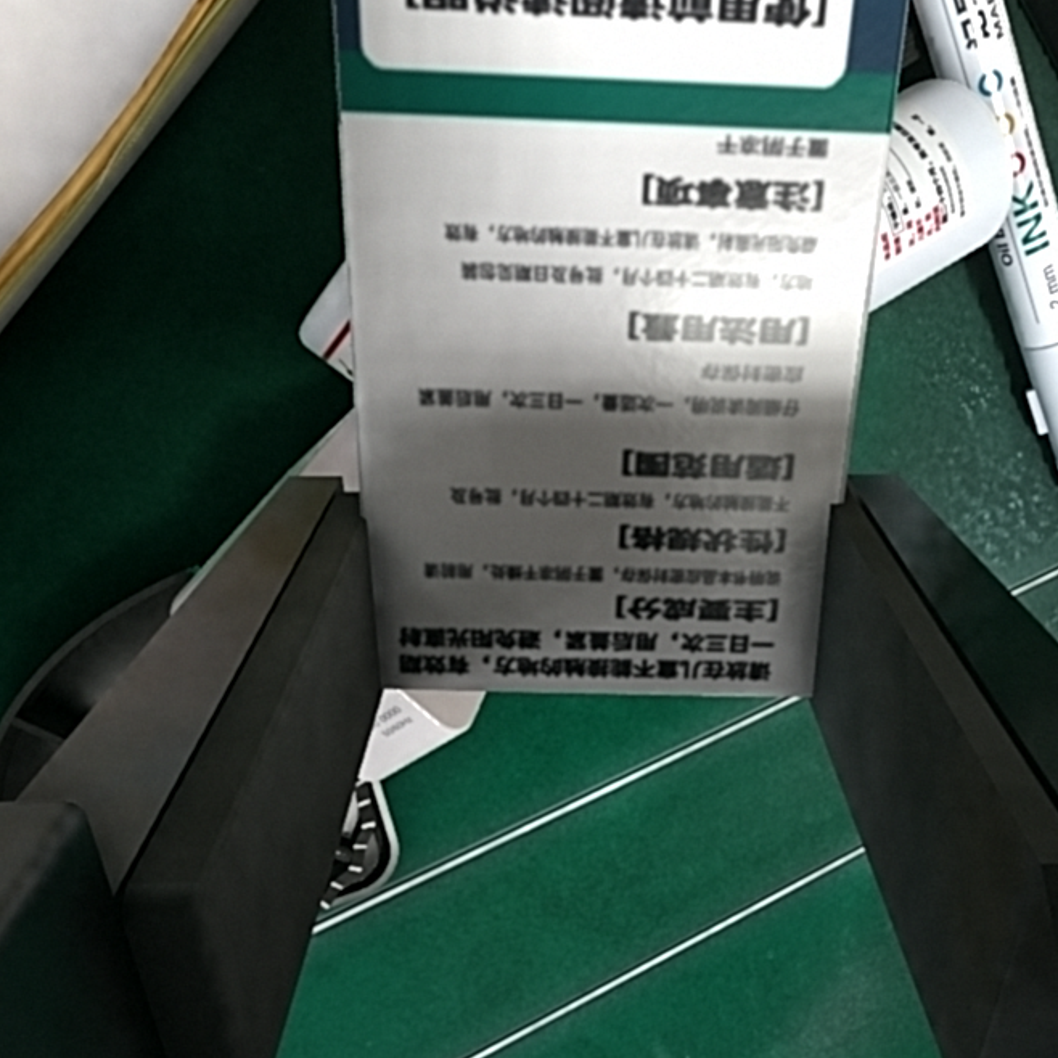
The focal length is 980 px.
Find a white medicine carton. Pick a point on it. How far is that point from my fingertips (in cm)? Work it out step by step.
Where the fingertips would meet: pixel (595, 568), depth ≈ 7.8 cm
White medicine carton: pixel (629, 351), depth ≈ 6.5 cm
Ahead = object depth - fingertip depth = 6.5 - 7.8 = -1.3 cm
Right of the fingertips ≈ 0.2 cm
Down from the fingertips ≈ -1.4 cm
Distance = √(ahead² + right² + down²) = √((-1.3)² + 0.2² + (-1.4)²) = 1.9 cm
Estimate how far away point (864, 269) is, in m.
0.064
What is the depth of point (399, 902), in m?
0.210
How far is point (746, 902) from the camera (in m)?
0.239
